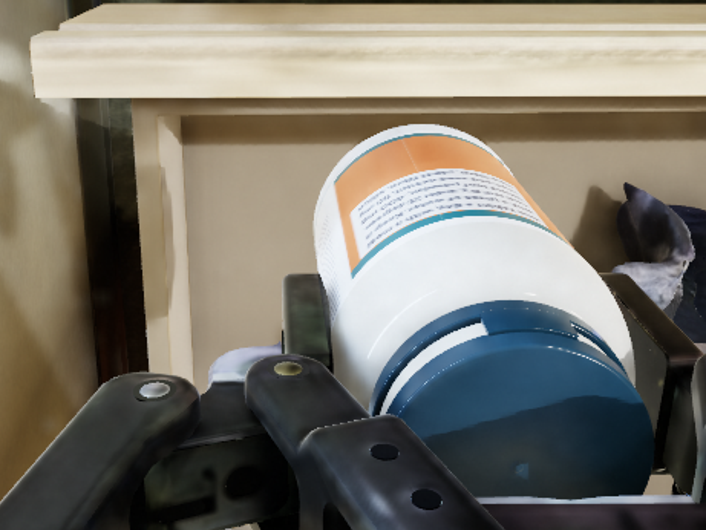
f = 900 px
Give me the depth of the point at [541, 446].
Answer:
12.7 cm
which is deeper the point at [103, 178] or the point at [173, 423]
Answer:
The point at [103, 178]
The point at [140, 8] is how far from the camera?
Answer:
36.8 cm
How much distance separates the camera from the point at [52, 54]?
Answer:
26.5 cm
